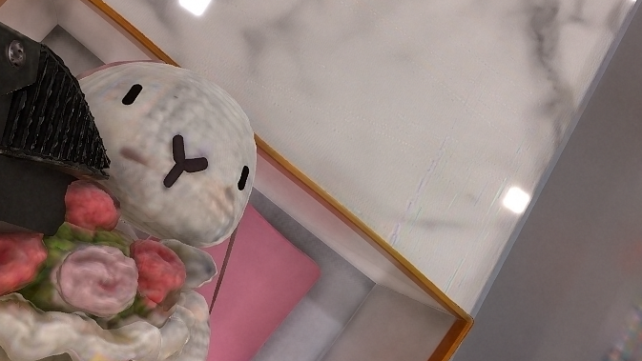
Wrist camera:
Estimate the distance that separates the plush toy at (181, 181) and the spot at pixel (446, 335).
14.8 cm.
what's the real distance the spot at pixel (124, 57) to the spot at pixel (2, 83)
17.0 cm.
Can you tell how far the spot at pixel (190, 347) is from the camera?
20.0 cm.
